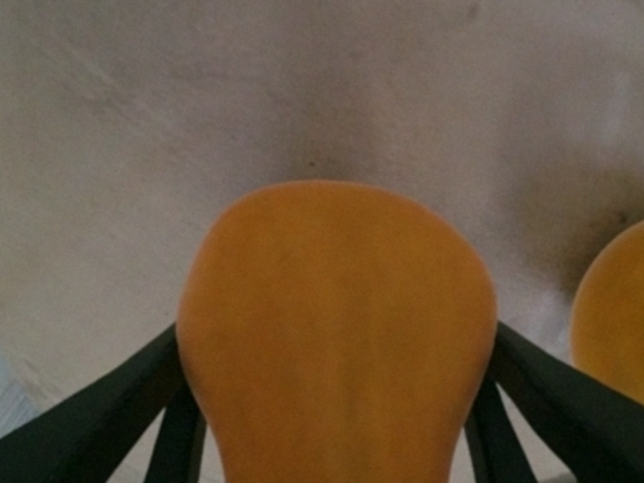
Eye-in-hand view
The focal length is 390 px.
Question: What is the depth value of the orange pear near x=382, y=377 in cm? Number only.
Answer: 5.2

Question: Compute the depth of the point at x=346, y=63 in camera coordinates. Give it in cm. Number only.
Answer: 10.9

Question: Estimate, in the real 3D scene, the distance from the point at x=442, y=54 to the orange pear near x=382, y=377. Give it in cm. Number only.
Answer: 9.5

